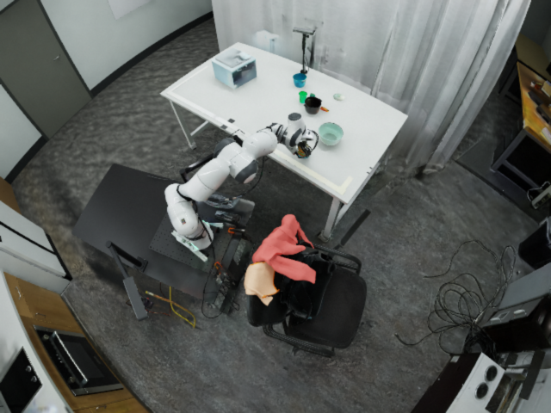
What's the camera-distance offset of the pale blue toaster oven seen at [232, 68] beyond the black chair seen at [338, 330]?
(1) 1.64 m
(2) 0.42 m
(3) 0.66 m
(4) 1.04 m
2
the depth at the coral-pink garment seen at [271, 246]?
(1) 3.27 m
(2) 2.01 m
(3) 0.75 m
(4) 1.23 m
4
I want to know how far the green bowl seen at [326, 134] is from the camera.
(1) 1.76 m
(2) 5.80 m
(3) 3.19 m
1
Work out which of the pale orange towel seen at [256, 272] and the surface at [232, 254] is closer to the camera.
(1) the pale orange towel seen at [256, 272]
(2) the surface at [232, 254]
1
